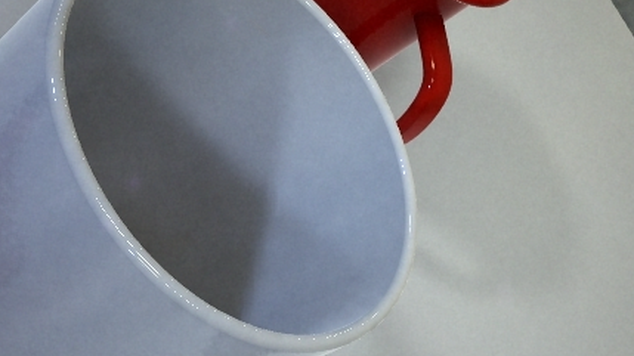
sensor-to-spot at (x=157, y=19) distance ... 0.21 m
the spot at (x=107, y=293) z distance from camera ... 0.16 m
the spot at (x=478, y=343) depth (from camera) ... 0.37 m
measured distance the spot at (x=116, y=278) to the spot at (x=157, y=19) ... 0.07 m
